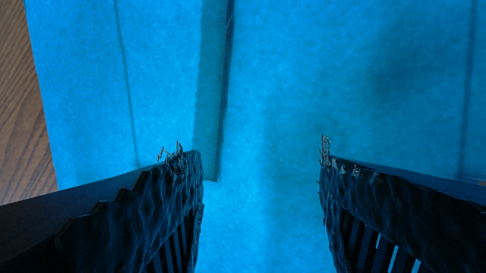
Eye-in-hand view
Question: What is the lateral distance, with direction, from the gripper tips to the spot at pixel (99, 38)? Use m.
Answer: 0.087 to the left

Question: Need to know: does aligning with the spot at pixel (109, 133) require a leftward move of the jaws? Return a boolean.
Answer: true

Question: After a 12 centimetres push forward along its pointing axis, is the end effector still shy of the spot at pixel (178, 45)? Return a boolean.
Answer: false

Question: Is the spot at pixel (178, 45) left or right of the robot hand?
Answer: left

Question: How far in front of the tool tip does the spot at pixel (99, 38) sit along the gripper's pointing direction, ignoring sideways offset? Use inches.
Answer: 3.9

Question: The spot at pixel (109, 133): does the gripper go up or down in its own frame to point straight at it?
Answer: down

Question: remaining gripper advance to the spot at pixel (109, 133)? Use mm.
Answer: 85

